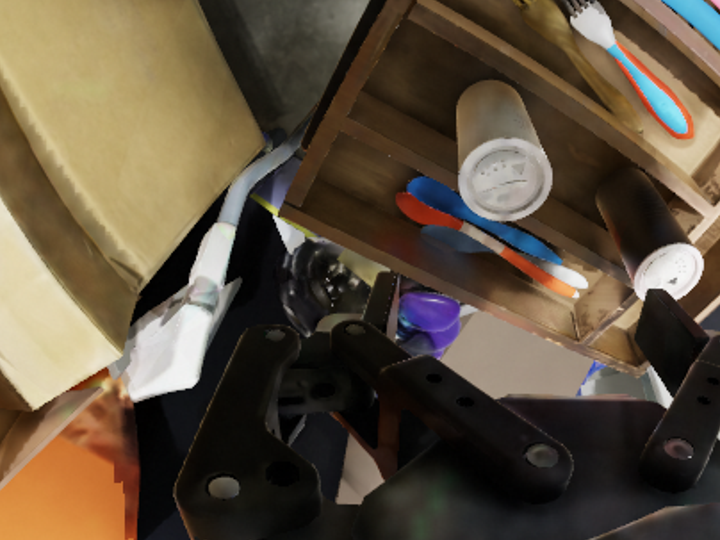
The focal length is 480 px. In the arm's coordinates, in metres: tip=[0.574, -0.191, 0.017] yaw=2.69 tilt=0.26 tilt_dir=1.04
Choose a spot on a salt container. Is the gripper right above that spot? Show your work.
Salt container: pixel (519, 175)
Going straight down, the gripper lands at: (508, 207)
Offset right in the picture ≈ 0.002 m
Offset up in the picture ≈ 0.018 m
Picture right, in the arm's axes = (cos(yaw), sin(yaw)) = (cos(2.69), sin(2.69)) = (-0.900, 0.436)
Picture up, in the arm's axes = (-sin(yaw), cos(yaw)) = (-0.436, -0.900)
Move = offset right × picture right + offset up × picture up = 0.002 × (-0.900, 0.436) + 0.018 × (-0.436, -0.900) = (-0.010, -0.015) m
Goal = tip + move = (0.574, -0.191) + (-0.010, -0.015) = (0.564, -0.206) m
Length of the move = √((-0.010)² + (-0.015)²) = 0.018 m
Lined up (within 0.02 m)? 0.018 < 0.02, so yes
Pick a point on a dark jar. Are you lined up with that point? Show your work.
Dark jar: pixel (647, 218)
Going straight down, the gripper lands at: (508, 207)
Offset right in the picture ≈ 0.085 m
Offset up in the picture ≈ -0.015 m
Picture right, in the arm's axes = (cos(yaw), sin(yaw)) = (cos(2.69), sin(2.69)) = (-0.900, 0.436)
Picture up, in the arm's axes = (-sin(yaw), cos(yaw)) = (-0.436, -0.900)
Move = offset right × picture right + offset up × picture up = 0.085 × (-0.900, 0.436) + (-0.015) × (-0.436, -0.900) = (-0.070, 0.051) m
Goal = tip + move = (0.574, -0.191) + (-0.070, 0.051) = (0.504, -0.140) m
Length of the move = √((-0.070)² + 0.051²) = 0.087 m
Lined up (within 0.02 m)? 0.087 ≥ 0.02, so no
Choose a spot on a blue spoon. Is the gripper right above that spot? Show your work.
Blue spoon: pixel (446, 196)
Going straight down, the gripper lands at: (508, 207)
Offset right in the picture ≈ -0.029 m
Offset up in the picture ≈ -0.042 m, after correcting for the viewing angle (in raw pixels, the point is above the landing spot)
Picture right, in the arm's axes = (cos(yaw), sin(yaw)) = (cos(2.69), sin(2.69)) = (-0.900, 0.436)
Picture up, in the arm's axes = (-sin(yaw), cos(yaw)) = (-0.436, -0.900)
Move = offset right × picture right + offset up × picture up = -0.029 × (-0.900, 0.436) + (-0.042) × (-0.436, -0.900) = (0.044, 0.025) m
Goal = tip + move = (0.574, -0.191) + (0.044, 0.025) = (0.618, -0.166) m
Length of the move = √(0.044² + 0.025²) = 0.051 m
Lined up (within 0.02 m)? 0.051 ≥ 0.02, so no
